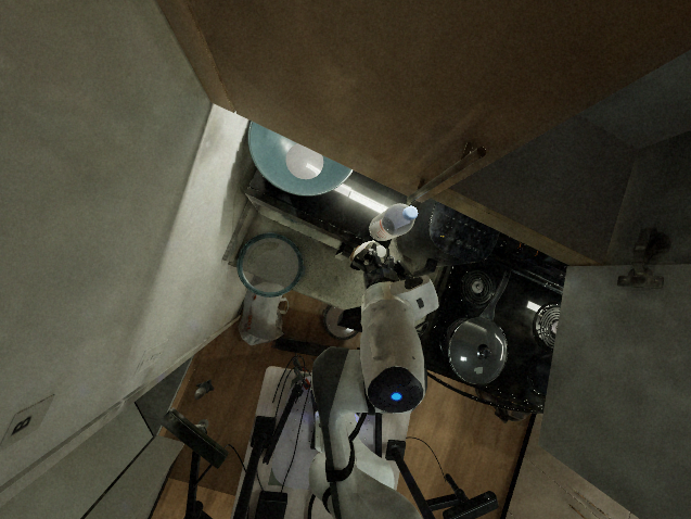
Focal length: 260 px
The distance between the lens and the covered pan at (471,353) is 101.3 cm.
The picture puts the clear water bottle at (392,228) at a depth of 65.7 cm.
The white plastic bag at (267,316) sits 156.9 cm from the camera.
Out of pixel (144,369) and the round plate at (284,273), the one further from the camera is the round plate at (284,273).
